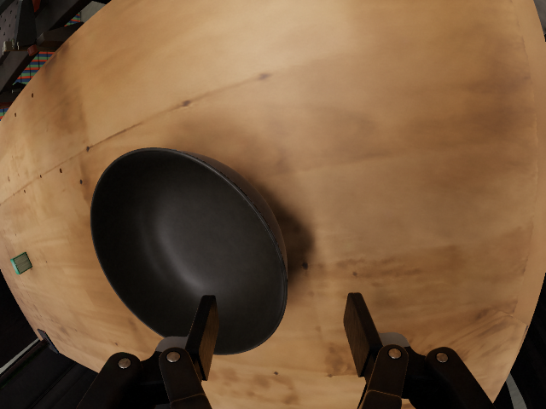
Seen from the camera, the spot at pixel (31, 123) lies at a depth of 279 mm.
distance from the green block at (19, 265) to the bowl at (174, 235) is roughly 458 mm
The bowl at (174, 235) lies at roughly 247 mm from the camera.
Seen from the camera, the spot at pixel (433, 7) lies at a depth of 133 mm.
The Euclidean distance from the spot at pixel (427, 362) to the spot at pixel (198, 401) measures 79 mm.
